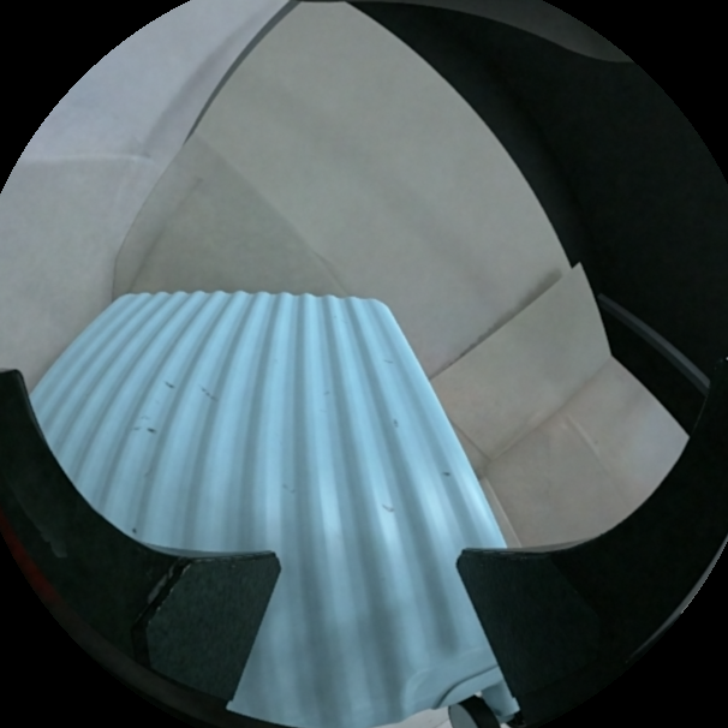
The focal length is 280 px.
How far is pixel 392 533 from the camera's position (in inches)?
4.75

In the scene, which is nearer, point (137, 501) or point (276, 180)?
point (137, 501)

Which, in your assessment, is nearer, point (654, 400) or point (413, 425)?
point (413, 425)

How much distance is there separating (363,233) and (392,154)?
0.474 feet

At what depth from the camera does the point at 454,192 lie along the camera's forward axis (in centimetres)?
41.2

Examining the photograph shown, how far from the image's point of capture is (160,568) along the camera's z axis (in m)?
0.033

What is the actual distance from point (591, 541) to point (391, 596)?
0.097m

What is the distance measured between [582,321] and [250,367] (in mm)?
834

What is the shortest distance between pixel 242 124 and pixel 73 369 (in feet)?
1.212

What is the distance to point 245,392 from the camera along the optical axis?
0.179 meters

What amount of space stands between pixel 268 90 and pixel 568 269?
0.786 m

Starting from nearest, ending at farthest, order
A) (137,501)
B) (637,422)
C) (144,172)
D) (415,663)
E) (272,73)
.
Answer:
(415,663), (137,501), (272,73), (144,172), (637,422)

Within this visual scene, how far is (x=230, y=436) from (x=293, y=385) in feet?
0.205

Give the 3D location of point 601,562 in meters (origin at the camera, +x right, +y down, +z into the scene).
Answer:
(0.043, 0.036, 0.028)

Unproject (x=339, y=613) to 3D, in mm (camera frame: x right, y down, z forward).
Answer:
(-11, 105, 84)

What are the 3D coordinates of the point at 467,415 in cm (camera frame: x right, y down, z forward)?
(29.1, 14.3, 73.4)

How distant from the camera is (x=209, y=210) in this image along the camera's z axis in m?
0.322

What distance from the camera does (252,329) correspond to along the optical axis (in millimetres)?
241

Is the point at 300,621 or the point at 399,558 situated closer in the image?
the point at 300,621

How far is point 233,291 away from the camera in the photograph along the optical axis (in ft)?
1.347

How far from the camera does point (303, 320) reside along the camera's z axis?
10.70 inches

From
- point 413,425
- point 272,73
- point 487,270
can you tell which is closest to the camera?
point 413,425

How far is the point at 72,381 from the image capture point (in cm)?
14.3
